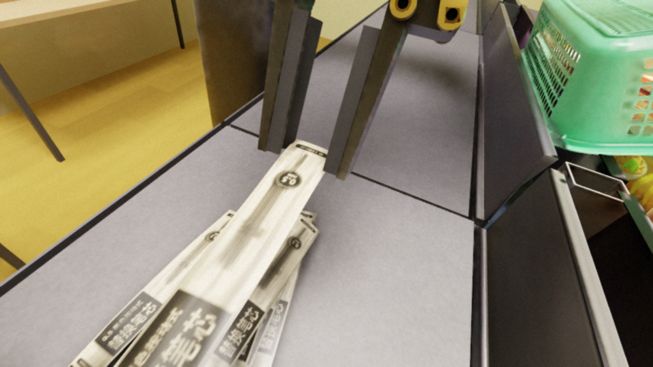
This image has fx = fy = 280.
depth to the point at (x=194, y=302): 10 cm
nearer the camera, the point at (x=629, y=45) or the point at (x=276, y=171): the point at (x=276, y=171)
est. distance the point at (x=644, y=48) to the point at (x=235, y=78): 57 cm
